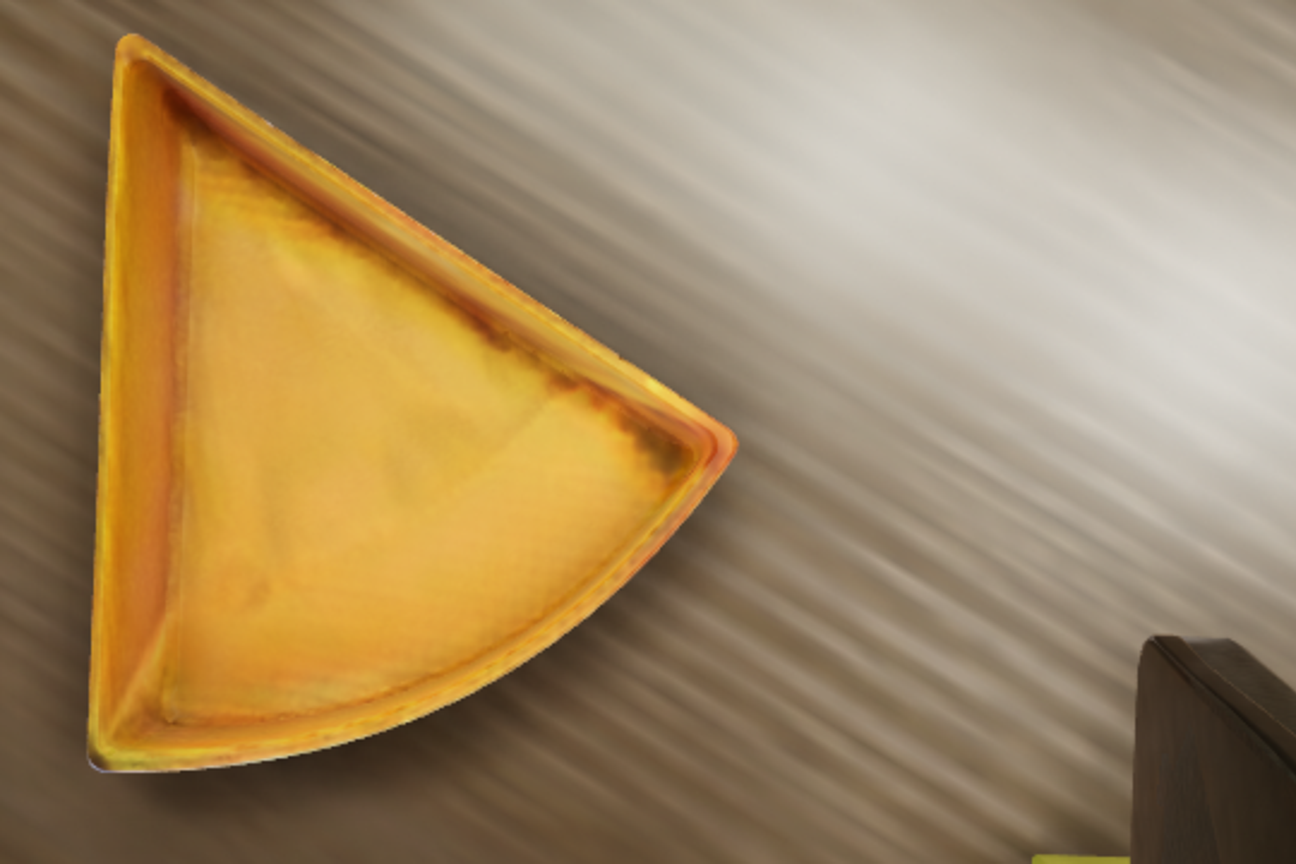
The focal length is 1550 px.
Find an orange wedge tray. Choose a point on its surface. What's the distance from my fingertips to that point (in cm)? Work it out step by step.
Where the fingertips would meet: at (566, 736), depth ≈ 11.2 cm
Orange wedge tray: at (435, 514), depth ≈ 15.7 cm
Forward = object depth - fingertip depth = 15.7 - 11.2 = 4.5 cm
Right of the fingertips ≈ -1.9 cm
Down from the fingertips ≈ -1.4 cm
Distance = √(forward² + right² + down²) = √(4.5² + (-1.9)² + (-1.4)²) = 5.1 cm
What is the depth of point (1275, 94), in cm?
16.9
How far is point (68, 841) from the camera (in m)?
0.159
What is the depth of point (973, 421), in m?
0.164
